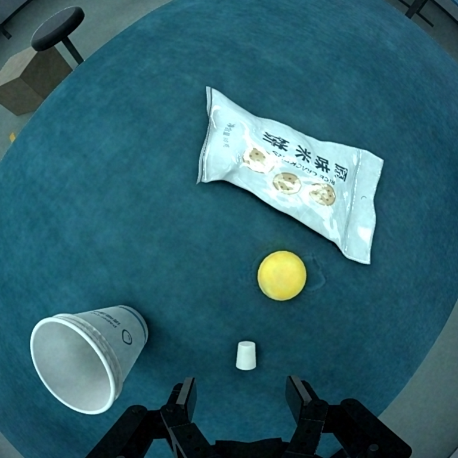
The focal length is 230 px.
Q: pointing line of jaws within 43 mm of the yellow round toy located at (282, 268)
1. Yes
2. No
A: 2. No
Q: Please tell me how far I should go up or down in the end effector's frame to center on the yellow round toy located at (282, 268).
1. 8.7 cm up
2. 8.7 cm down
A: 1. 8.7 cm up
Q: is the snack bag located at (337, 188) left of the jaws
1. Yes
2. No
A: 2. No
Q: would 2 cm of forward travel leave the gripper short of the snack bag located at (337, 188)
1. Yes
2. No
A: 1. Yes
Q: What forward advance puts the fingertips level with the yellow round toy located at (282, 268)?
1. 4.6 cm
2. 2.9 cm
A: 1. 4.6 cm
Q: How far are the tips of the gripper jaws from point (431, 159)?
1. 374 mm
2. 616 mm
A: 1. 374 mm
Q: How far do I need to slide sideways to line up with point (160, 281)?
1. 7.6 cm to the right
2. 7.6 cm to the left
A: 2. 7.6 cm to the left
